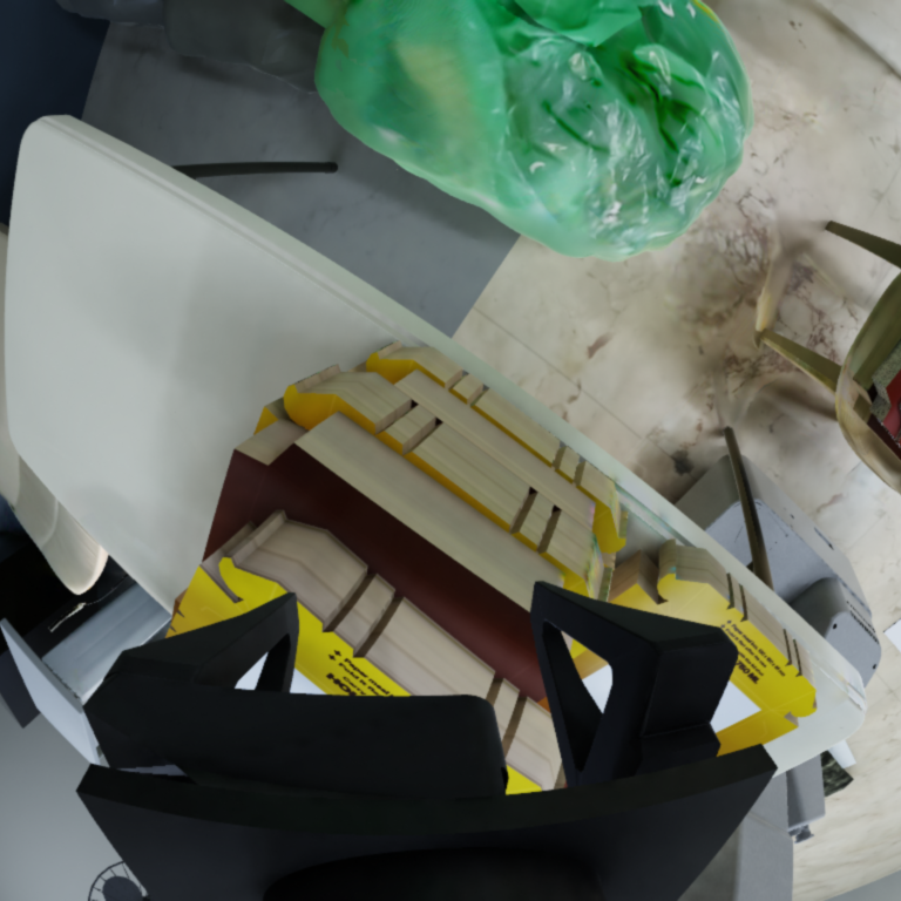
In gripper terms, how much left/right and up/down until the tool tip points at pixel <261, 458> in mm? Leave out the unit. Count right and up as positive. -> (-74, 16)
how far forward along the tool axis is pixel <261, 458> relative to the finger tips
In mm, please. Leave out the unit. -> 105
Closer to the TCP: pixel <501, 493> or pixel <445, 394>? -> pixel <501, 493>
